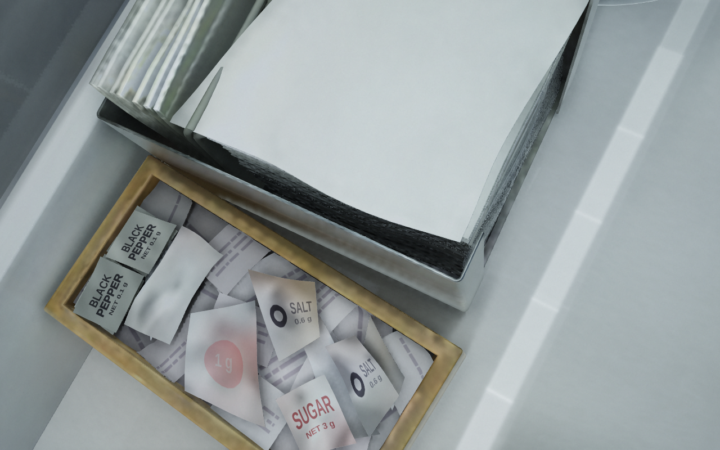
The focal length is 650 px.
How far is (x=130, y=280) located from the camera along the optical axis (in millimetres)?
299

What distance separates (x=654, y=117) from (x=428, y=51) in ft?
0.504

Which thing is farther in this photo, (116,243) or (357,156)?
(116,243)

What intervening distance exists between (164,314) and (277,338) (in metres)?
0.055

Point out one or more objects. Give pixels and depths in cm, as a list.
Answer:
- white packet (182,277): 29.5 cm
- pepper packet (151,243): 30.2 cm
- salt packet (368,378): 27.0 cm
- napkin (363,115): 25.1 cm
- sugar packet (307,412): 27.0 cm

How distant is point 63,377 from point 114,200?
4.24 inches

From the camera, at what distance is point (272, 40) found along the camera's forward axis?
26.6cm

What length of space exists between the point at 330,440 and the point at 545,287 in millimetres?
135

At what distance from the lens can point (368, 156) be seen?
0.247 m

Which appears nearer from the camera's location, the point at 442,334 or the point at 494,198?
the point at 494,198

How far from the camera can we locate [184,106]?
0.266 metres

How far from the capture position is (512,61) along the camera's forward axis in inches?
9.76

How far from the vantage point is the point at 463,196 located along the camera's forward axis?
0.240 meters

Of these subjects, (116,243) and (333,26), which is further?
(116,243)

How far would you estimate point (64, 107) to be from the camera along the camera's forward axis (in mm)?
285

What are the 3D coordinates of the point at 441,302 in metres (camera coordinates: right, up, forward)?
(0.042, -0.040, 0.335)

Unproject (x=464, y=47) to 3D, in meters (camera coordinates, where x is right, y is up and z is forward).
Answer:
(0.040, 0.069, 0.250)

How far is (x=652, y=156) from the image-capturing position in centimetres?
33.3
